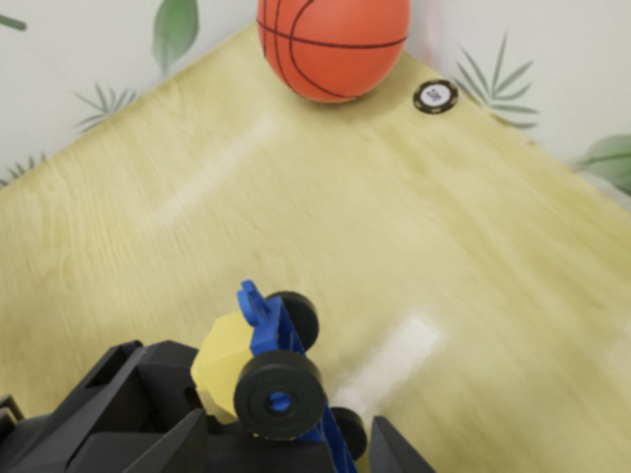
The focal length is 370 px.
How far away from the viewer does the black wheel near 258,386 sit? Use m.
Maybe 0.107 m.
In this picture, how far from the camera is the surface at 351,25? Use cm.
The surface at 351,25 sits about 26.6 cm away.
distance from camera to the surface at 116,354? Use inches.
Around 6.9 in.
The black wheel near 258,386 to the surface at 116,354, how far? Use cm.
roughly 10.7 cm
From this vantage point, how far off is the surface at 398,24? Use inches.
I'd estimate 11.2 in.
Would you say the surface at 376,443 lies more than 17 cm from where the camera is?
No
